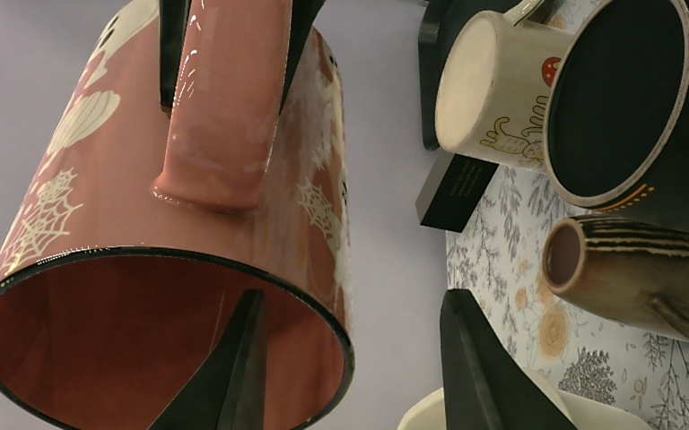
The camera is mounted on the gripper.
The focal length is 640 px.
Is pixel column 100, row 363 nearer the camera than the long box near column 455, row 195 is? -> Yes
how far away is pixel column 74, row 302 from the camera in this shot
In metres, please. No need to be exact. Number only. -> 0.19
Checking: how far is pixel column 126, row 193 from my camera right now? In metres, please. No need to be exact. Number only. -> 0.13
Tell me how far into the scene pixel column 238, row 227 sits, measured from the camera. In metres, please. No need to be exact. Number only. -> 0.13
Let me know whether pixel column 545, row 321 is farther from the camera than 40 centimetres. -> Yes
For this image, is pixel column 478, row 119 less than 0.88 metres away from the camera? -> Yes
